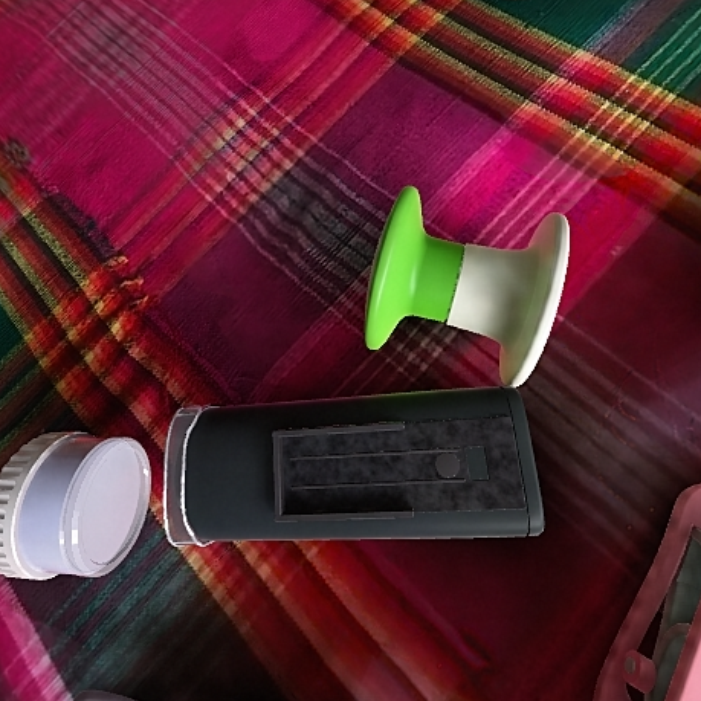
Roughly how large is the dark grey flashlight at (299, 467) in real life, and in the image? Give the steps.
True size ≈ 6.8 cm
Edges: (163, 472), (534, 460)
Size in the image = √((534 - 163)² + (472 - 460)²) = 371 px
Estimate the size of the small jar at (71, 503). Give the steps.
True size ≈ 2.7 cm
Edges: (24, 498), (146, 511)
Size in the image = √((146 - 24)² + (511 - 498)²) = 123 px
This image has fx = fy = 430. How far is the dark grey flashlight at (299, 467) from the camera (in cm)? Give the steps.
Distance from the camera = focal length · true size / size in the image = 430 · 6.8 / 371 = 7.9 cm
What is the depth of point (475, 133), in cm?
11.5
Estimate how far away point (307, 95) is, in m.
0.128
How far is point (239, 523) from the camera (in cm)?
7.9
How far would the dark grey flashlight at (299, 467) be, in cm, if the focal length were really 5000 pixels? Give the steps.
Distance from the camera = focal length · true size / size in the image = 5000 · 6.8 / 371 = 91.6 cm
